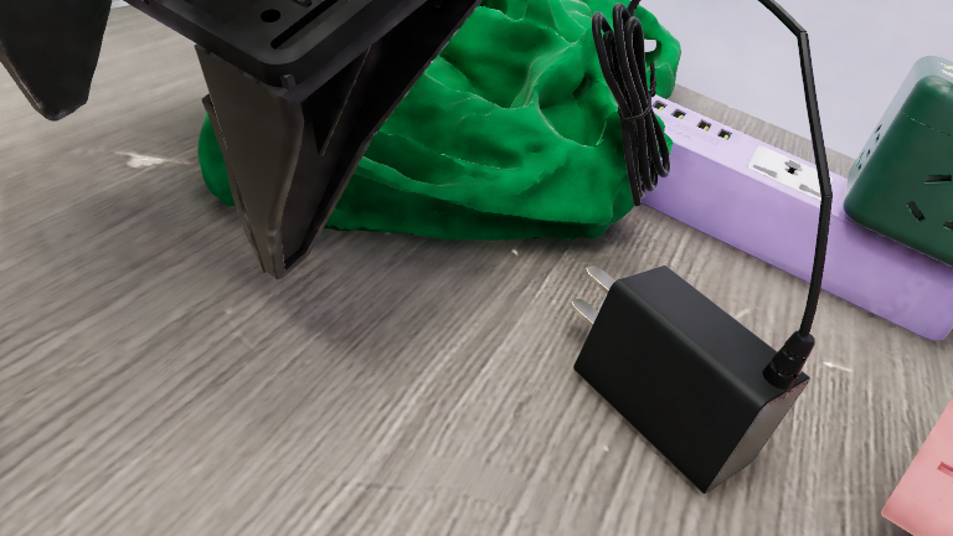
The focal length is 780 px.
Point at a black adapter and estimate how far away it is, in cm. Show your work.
Location: (690, 411)
Edges: (588, 333), (779, 424)
Span in pixels = √((779 − 588)² + (424 − 333)²) = 212 px
Real span ≈ 5.4 cm
Depth = focal length × real span ÷ span in pixels = 780 × 5.4 ÷ 212 = 19.9 cm
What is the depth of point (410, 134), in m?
0.293
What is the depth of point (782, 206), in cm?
30.8
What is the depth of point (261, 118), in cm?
13.8
